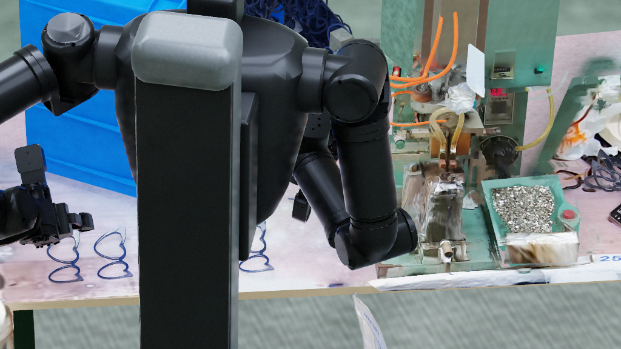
The z-distance from the camera to pixel 267,126 is 3.86 meters.
The range from the camera to pixel 452,126 is 4.31 meters.
Between pixel 470,264 and pixel 50,225, the distance is 0.78 meters.
The distance separating pixel 438,123 and pixel 79,37 is roughly 0.74 meters.
Pixel 526,69 appears at a camera distance of 4.33 meters.
